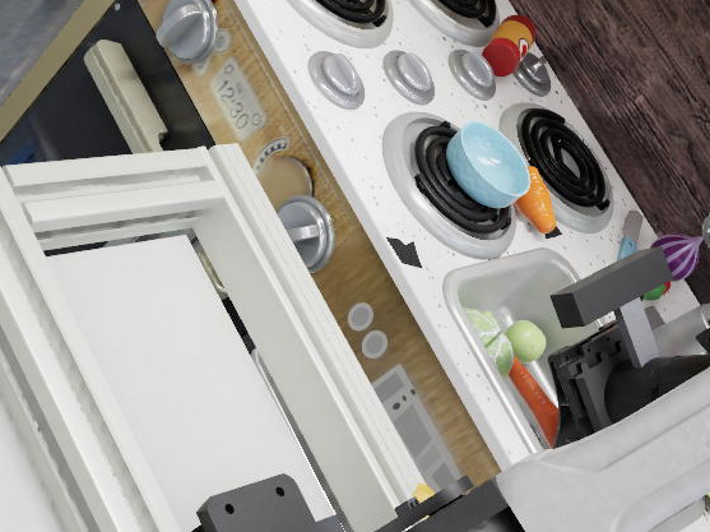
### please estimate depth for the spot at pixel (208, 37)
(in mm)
1050 mm or so.

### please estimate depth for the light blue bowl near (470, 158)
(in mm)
1068 mm or so.

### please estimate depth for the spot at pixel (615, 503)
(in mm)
602 mm or so.

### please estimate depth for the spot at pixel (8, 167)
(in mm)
755 mm or so.

